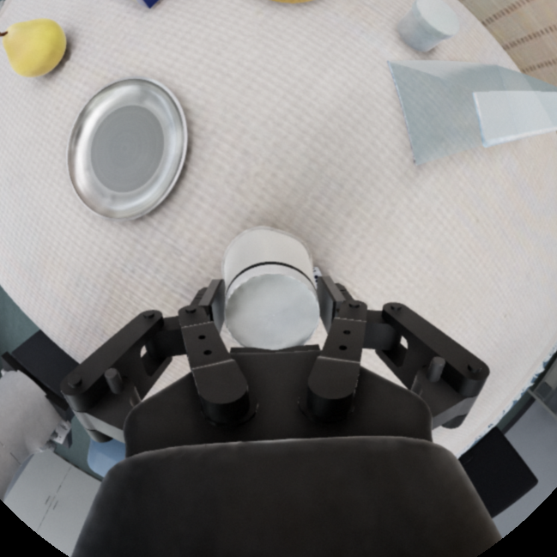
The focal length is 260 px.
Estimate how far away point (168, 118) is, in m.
0.20
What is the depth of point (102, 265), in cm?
23.5
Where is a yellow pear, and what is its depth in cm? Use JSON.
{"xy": [48, 57], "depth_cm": 14.7}
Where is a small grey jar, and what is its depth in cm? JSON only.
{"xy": [420, 42], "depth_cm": 17.3}
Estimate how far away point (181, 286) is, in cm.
24.2
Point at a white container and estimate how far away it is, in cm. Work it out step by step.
Location: (289, 316)
Endpoints: (225, 290), (314, 285)
Size in the image = √((314 − 225)² + (290 − 285)²) = 89 px
Actual size ≈ 4.7 cm
Distance from the camera = focal length × actual size / size in the image = 260 × 4.7 / 89 = 13.7 cm
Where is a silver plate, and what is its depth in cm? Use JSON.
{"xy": [134, 174], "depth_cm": 21.4}
